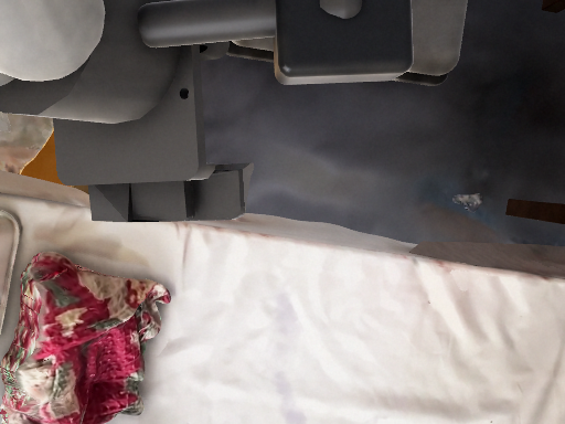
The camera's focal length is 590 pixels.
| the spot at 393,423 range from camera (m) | 0.59 |
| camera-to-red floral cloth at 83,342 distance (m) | 0.51 |
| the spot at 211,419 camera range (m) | 0.57 |
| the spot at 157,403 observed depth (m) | 0.57 |
